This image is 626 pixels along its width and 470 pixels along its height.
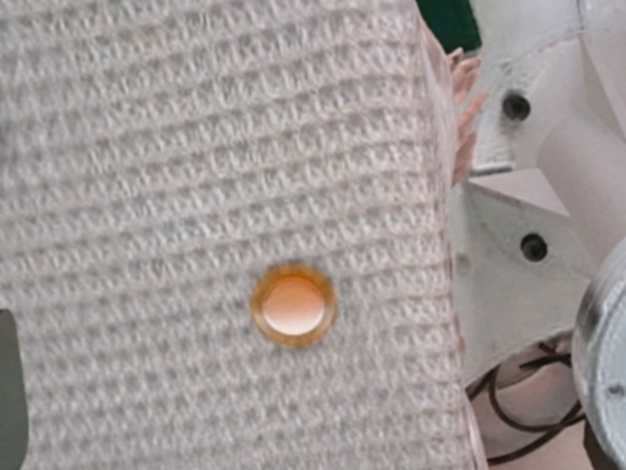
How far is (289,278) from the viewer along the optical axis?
378 mm

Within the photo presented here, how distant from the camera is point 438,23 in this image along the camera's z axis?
101.3 centimetres

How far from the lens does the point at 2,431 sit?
139 millimetres

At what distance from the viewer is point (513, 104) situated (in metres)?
1.035
